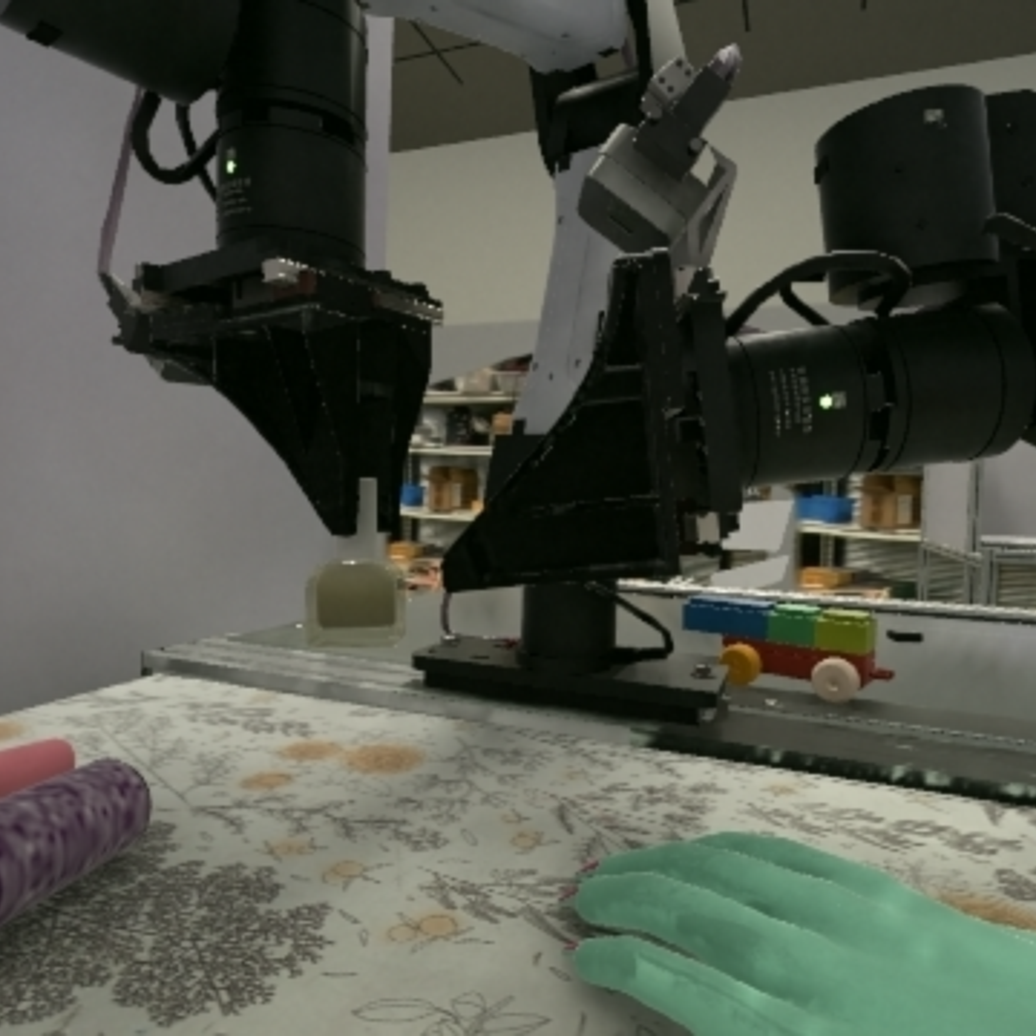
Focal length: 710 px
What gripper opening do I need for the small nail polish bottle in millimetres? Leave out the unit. 36
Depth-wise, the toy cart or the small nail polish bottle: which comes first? small nail polish bottle
